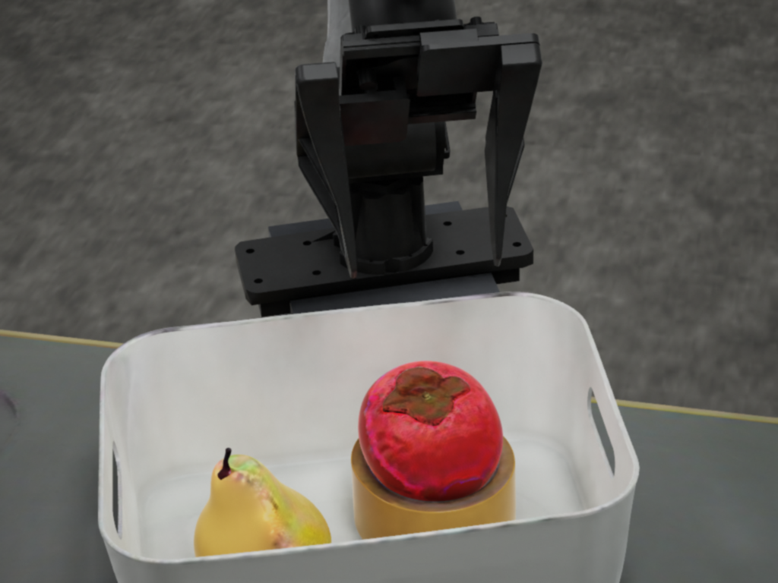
Q: Can you estimate how wide the red persimmon actually is? Answer in millimeters.
A: 80 millimeters
Q: camera to the red persimmon distance pls
Answer in millimeters.
A: 1102 millimeters
